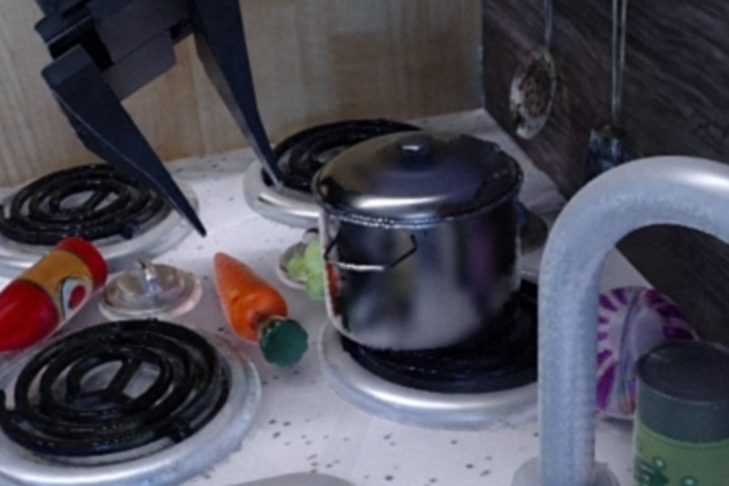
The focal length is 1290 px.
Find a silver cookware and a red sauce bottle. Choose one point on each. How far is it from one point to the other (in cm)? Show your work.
Silver cookware: pixel (382, 179), depth ≈ 54.9 cm
Red sauce bottle: pixel (41, 305), depth ≈ 63.0 cm
Gap in the image plane ≈ 16.8 cm
Depth gap = 63.0 - 54.9 = 8.1 cm
Straight-line distance = √(gap in the image plane² + depth gap²) = √(16.8² + 8.1²) = 18.7 cm
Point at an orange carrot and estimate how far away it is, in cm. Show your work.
Location: (254, 305)
Edge pixels: (233, 331), (275, 288)
Span in the image = √((275 - 233)² + (331 - 288)²) = 60 px
Actual span ≈ 2.9 cm
Depth = focal length × actual span / span in the image = 1290 × 2.9 / 60 = 62.4 cm
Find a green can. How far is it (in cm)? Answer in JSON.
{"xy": [710, 385], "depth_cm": 45.2}
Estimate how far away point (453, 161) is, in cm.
55.3
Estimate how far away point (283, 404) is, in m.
0.579
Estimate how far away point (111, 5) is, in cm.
53.3
